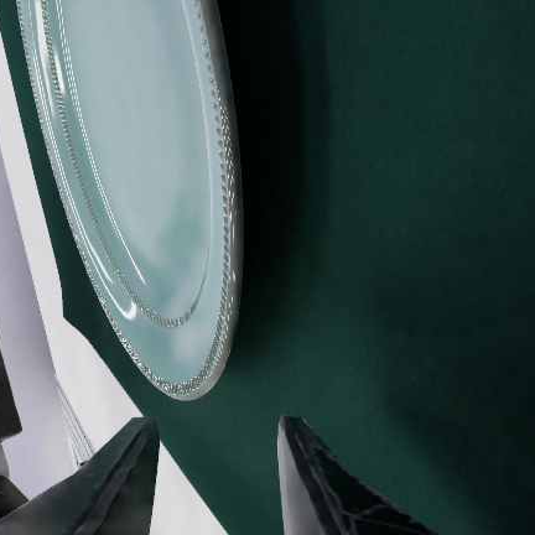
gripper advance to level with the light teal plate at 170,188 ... 0.10 metres
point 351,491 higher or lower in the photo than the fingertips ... Lower
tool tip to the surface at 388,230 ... 0.05 metres
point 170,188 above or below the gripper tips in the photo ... Above
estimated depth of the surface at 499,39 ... 0.09 metres
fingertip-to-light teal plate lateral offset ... Left: 0.02 metres
